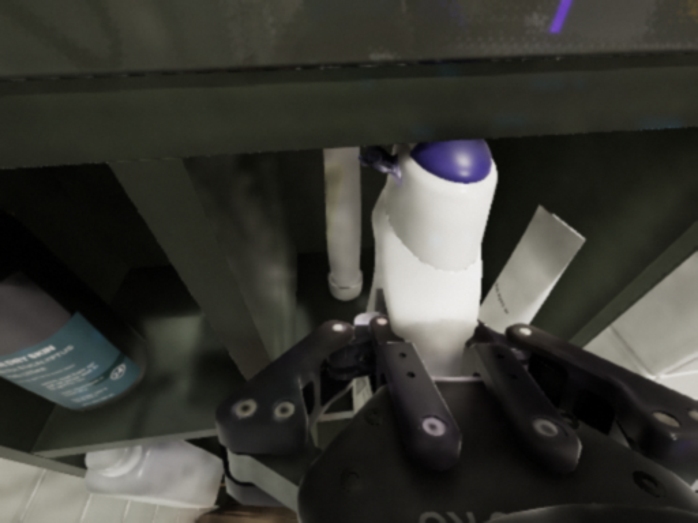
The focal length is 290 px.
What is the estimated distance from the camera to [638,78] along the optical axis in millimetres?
79

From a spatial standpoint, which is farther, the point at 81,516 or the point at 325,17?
the point at 81,516

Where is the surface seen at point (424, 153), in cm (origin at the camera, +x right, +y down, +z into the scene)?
(2.2, -3.2, 8.7)

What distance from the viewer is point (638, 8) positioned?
0.216ft

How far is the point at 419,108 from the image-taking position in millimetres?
78

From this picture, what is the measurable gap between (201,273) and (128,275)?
1.054ft

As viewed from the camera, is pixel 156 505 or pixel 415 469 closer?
pixel 415 469

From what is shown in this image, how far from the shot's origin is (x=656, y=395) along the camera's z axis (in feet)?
0.270

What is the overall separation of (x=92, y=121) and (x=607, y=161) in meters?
0.222

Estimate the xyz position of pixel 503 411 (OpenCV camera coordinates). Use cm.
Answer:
(3.9, 3.8, 7.5)

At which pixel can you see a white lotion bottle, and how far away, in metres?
(458, 183), 0.081 metres

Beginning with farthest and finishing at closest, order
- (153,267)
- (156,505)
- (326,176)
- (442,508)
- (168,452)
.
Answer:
(156,505) > (153,267) > (168,452) > (326,176) > (442,508)

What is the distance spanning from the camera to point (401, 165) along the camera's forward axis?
0.094 meters

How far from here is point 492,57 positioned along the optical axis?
0.069m

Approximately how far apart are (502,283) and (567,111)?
12.6 centimetres

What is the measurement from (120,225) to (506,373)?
380mm

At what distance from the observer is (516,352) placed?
113 mm

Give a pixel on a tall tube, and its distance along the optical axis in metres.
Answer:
[346, 267], 0.289 metres

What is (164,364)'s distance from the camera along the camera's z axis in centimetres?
27.8
